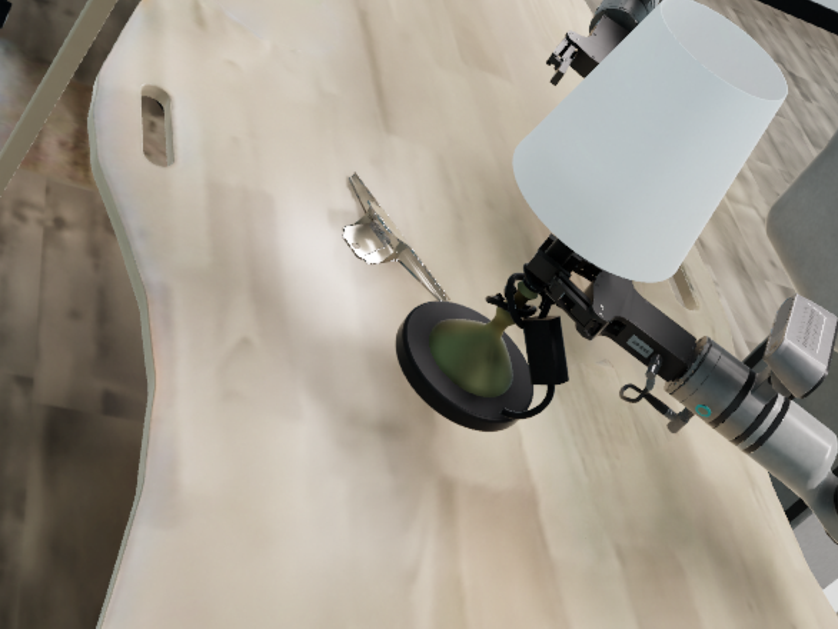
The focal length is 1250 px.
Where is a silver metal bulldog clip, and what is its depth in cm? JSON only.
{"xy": [373, 250], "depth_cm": 127.9}
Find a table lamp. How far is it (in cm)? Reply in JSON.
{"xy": [602, 199], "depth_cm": 90.3}
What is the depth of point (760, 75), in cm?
93.6
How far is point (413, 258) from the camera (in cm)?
131.0
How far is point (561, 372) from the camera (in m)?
1.028
